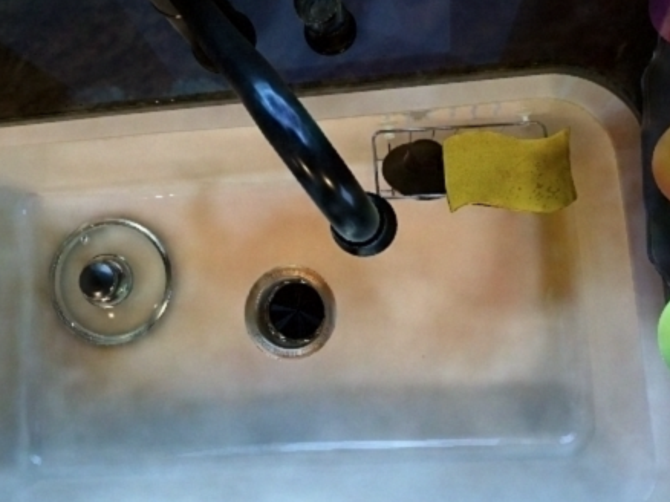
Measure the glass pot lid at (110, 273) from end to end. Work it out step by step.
Physical size: about 15.5 cm
Endpoints: (110, 217), (110, 344)
Size in pixels = 344 - 217 = 127 px
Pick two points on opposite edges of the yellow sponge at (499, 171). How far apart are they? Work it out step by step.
Physical size: about 11.5 cm
Endpoints: (445, 174), (570, 168)
Size in pixels = sqrt((570 - 445)^2 + (174 - 168)^2) = 125 px
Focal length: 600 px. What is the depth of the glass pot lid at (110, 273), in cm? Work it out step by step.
Depth = focal length * physical size / size in pixels = 600 * 15.5 / 127 = 73.2 cm
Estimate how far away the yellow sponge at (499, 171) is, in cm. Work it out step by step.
Depth = focal length * physical size / size in pixels = 600 * 11.5 / 125 = 55.2 cm
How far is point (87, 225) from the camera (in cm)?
74.4
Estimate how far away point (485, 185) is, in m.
0.563
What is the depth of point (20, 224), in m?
0.756
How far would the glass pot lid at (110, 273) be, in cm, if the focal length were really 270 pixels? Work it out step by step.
Depth = focal length * physical size / size in pixels = 270 * 15.5 / 127 = 33.0 cm
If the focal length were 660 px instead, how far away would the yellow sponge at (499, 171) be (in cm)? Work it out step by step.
Depth = focal length * physical size / size in pixels = 660 * 11.5 / 125 = 60.7 cm
